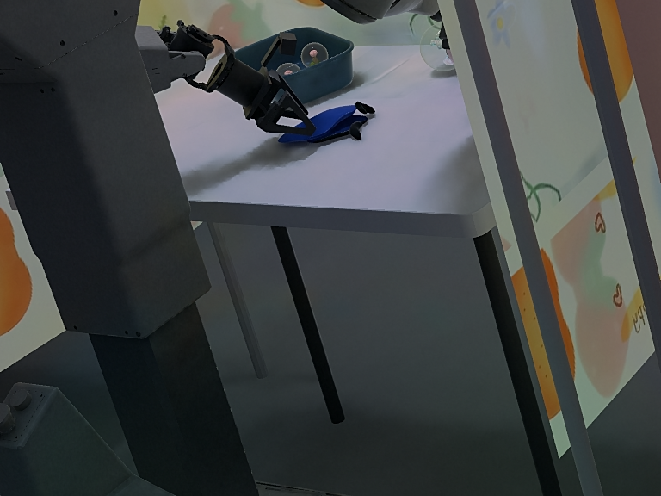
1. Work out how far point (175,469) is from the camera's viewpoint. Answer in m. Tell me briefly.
The depth is 2.94 meters.
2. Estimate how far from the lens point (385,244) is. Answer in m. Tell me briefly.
4.65 meters or so.
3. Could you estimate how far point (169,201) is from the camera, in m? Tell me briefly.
The depth is 2.83 meters.
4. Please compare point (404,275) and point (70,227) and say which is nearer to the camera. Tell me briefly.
That would be point (70,227).
